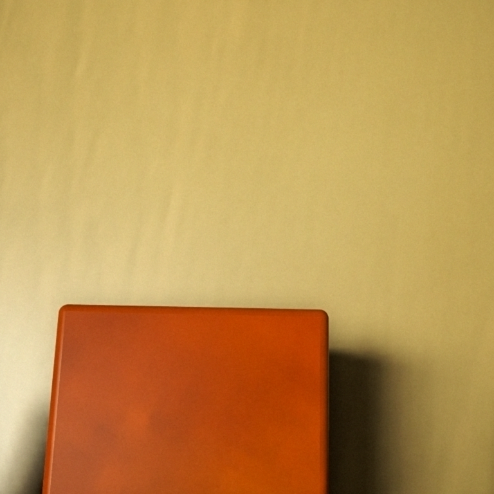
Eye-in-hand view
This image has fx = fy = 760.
<question>For alignment with the spot at pixel (x=453, y=13), what lateral step should the arm take? Roughly is fine.</question>
<answer>right by 2 inches</answer>
<question>The spot at pixel (x=44, y=341) sits on which side of the fingers, left or right?</question>
<answer>left</answer>
<question>Is the spot at pixel (x=336, y=13) inside 1 inch of the manipulator's finger tips? Return a boolean.</question>
<answer>false</answer>
